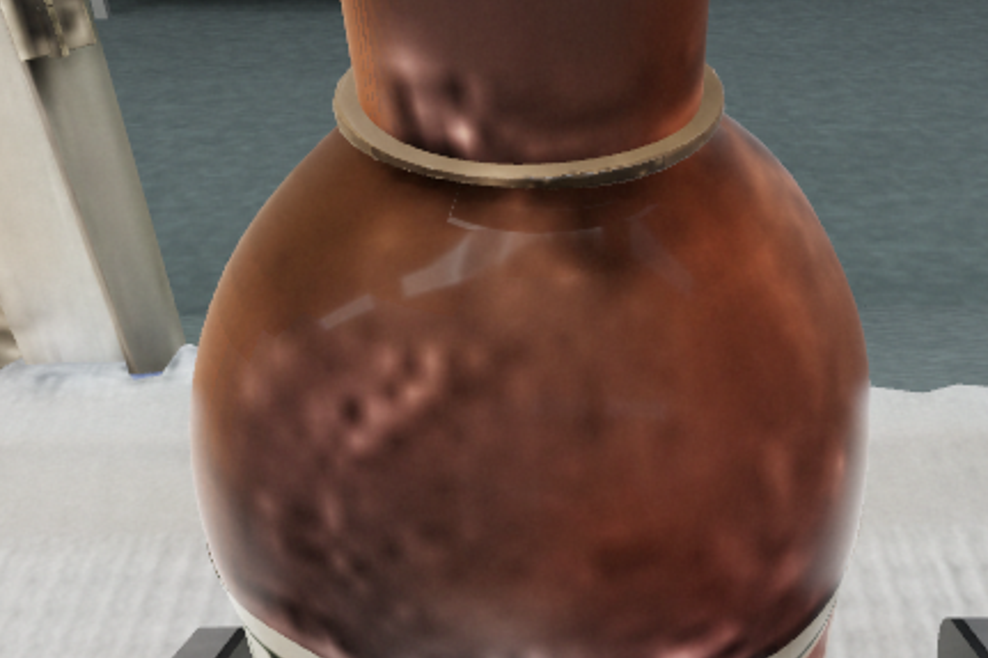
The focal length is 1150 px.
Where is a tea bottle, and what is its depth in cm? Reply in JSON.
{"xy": [610, 425], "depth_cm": 8.4}
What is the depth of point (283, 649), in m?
0.099
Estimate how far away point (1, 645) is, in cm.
28.3
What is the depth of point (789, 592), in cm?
9.4
